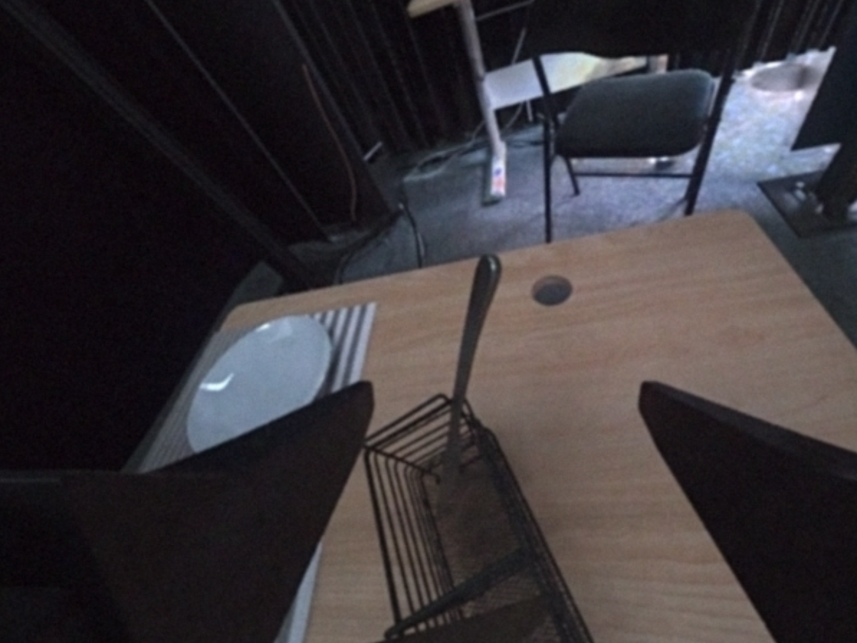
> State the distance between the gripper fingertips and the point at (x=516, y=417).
24.1 cm
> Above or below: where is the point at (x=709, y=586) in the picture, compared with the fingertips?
below
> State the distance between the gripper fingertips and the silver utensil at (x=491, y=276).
7.1 cm
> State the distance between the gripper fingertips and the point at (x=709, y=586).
25.6 cm
